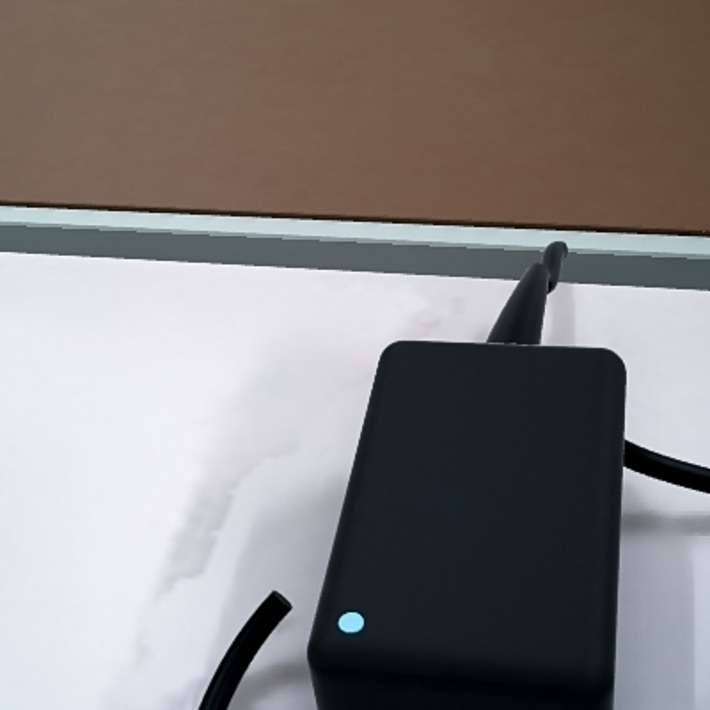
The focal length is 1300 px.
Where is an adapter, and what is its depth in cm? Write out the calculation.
Location: (442, 476)
Edges: (337, 523), (621, 534)
Size in the image = √((621 - 337)² + (534 - 523)²) = 284 px
Physical size ≈ 4.2 cm
Depth = focal length × physical size / size in the image = 1300 × 4.2 / 284 = 19.2 cm
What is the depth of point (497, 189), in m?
0.308
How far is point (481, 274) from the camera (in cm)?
30.0
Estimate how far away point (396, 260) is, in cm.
30.3
